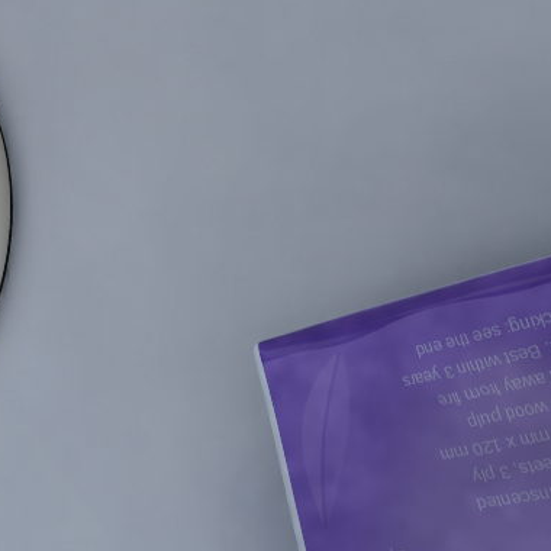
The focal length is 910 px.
Question: How far does the spot at (x=387, y=83) lie from the point of view of this shot? Roughly is fine.
Answer: 11 inches

Question: distance camera the spot at (x=528, y=529)
Roughly is fine.
Answer: 7 inches

Question: How far is the spot at (x=55, y=540) from me, looking through this camera? Roughly is fine.
Answer: 12 inches

Question: depth of the spot at (x=229, y=396)
Roughly is fine.
Answer: 11 inches

Question: Please report the distance between the lens and the spot at (x=173, y=215). Roughly is fine.
Answer: 12 inches

Question: How far into the scene is the spot at (x=167, y=116), counting from the camera? Roughly is fine.
Answer: 12 inches

Question: I'd like the distance from the camera to the spot at (x=86, y=450). Roughly is fine.
Answer: 12 inches

